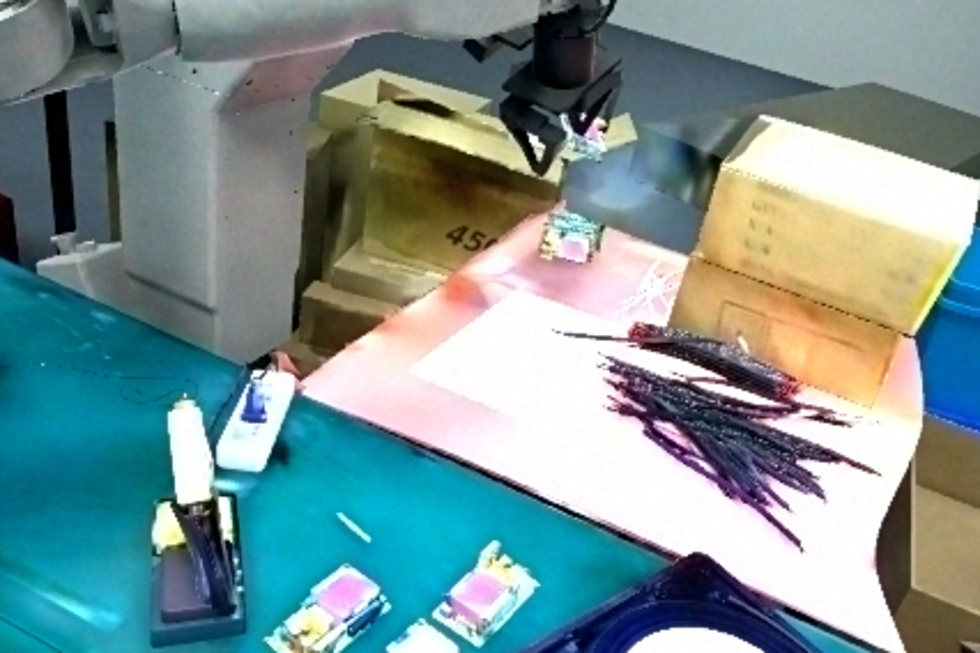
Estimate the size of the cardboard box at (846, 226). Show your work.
Physical size ≈ 30.0 cm
Opposite edges: (715, 182), (956, 263)
Size in pixels = √((956 - 715)² + (263 - 182)²) = 254 px
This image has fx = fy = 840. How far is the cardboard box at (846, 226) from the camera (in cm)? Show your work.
Distance from the camera = focal length × physical size / size in pixels = 840 × 30.0 / 254 = 99.2 cm
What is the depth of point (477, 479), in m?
0.854
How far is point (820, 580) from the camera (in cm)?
81.3
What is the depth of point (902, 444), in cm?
105.4
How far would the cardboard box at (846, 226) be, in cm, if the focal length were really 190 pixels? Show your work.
Distance from the camera = focal length × physical size / size in pixels = 190 × 30.0 / 254 = 22.4 cm
